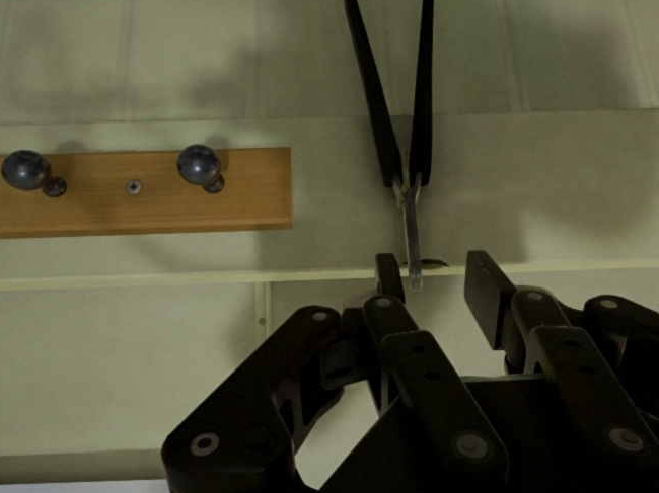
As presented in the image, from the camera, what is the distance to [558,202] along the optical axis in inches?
9.16

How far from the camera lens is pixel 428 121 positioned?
0.217 m

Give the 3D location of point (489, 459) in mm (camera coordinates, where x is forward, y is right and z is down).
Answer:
(67, 25, 34)

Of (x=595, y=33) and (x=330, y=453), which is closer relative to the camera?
(x=330, y=453)

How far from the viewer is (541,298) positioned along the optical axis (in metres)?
0.121

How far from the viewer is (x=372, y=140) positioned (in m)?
0.246

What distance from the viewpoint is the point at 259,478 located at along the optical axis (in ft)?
0.248

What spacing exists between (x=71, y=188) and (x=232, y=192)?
0.270 feet

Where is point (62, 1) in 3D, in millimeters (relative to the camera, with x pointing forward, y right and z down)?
(305, -180, -166)

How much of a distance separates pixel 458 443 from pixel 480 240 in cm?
17.3

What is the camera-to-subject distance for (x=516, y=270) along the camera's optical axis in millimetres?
242

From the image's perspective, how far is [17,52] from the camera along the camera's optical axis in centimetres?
29.5

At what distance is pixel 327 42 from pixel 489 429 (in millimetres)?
277

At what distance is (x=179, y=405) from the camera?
233mm

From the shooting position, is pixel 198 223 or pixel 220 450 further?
pixel 198 223

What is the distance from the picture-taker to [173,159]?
231 mm

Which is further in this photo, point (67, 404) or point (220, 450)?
point (67, 404)

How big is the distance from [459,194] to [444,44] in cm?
12.0

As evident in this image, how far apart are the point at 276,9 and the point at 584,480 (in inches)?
12.38

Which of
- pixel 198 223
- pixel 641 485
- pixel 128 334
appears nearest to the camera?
pixel 641 485

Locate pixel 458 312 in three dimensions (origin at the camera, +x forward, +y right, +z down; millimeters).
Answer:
(241, 74, 37)

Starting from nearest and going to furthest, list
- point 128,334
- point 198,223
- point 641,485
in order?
point 641,485
point 198,223
point 128,334

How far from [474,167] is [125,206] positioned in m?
0.187
